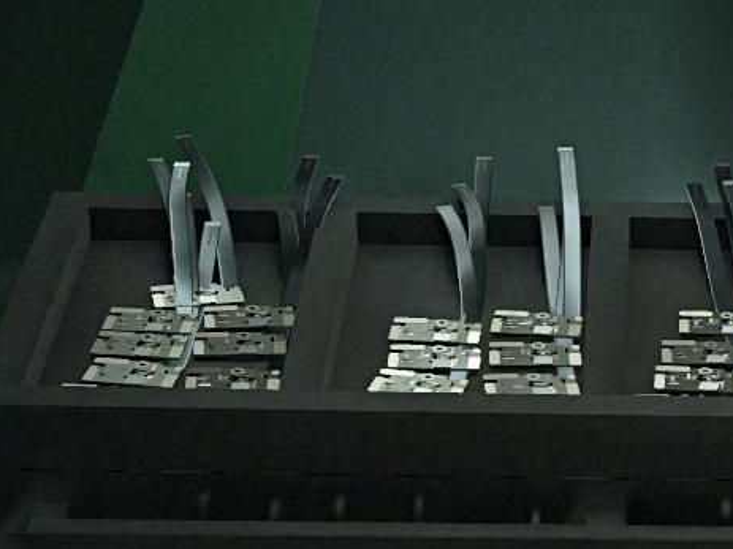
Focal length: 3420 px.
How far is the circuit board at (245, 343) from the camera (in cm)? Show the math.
Real size: about 3.6 cm
Edge pixels: (194, 346), (286, 342)
Size in pixels = sqrt((286 - 194)^2 + (346 - 342)^2) = 92 px
Distance = focal length * real size / size in pixels = 3420 * 3.6 / 92 = 133.8 cm
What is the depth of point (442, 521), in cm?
131.7
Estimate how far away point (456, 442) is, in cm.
130.2
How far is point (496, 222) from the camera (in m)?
1.472
